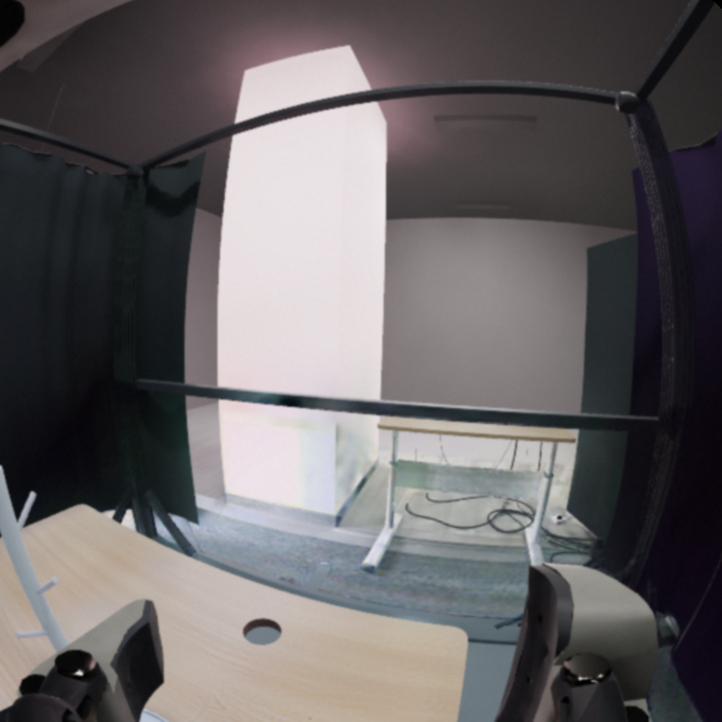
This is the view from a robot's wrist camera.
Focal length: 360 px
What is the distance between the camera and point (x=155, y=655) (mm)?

57

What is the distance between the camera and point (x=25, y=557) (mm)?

184

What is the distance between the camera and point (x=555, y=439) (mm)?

1220

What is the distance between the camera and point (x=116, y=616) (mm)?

57

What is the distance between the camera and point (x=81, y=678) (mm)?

27

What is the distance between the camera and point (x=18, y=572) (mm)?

175

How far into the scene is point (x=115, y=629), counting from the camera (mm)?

51

